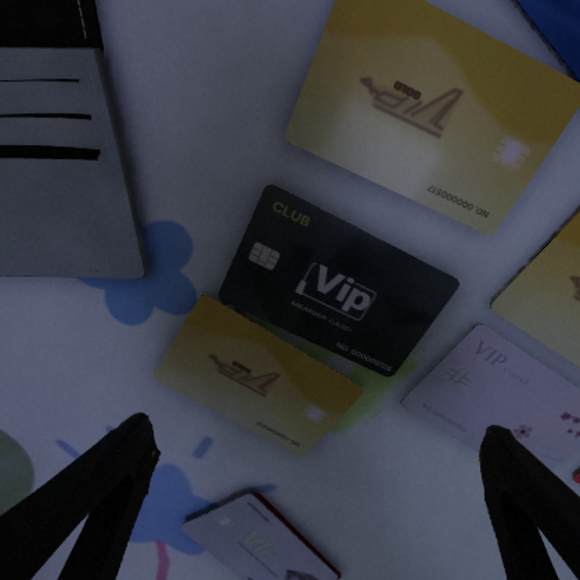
1. What is the maximum extent of the black vip card near (373, 280)?
85 millimetres
2. Figure out whether the pale lavender card near (265, 565) or the black vip card near (373, 280) is nearer the camera.
the black vip card
3. how far away is the pale pink floral card near (517, 379) from the camera in this shot
151 millimetres
